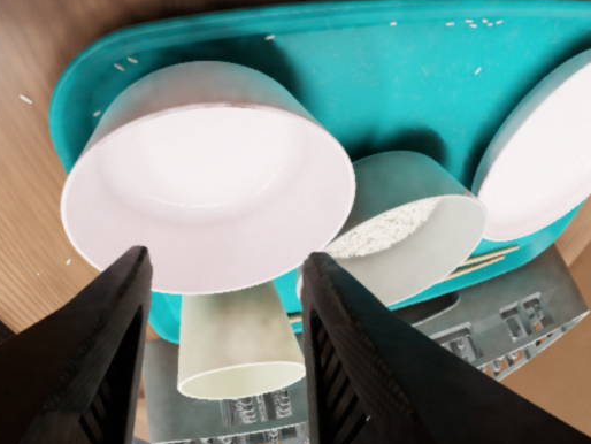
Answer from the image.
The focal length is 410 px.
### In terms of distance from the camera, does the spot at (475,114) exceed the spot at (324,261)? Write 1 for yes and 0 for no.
1

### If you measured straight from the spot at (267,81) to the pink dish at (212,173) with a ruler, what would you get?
0.069 m

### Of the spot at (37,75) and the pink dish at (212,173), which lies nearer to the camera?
The spot at (37,75)

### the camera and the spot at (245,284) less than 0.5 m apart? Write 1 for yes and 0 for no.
1

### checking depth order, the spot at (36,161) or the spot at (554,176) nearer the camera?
The spot at (36,161)

